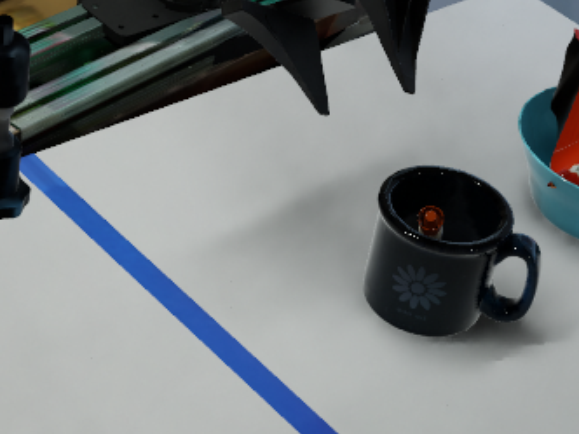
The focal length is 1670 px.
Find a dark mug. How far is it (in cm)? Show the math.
Pixel: (443, 304)
Opposite edges: (371, 239), (540, 270)
Size in pixels = √((540 − 371)² + (270 − 239)²) = 172 px
Actual size ≈ 12.8 cm
Distance = focal length × actual size / size in pixels = 1670 × 12.8 / 172 = 124.3 cm
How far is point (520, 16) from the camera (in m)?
1.692
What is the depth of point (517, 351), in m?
1.280
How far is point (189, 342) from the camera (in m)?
1.232
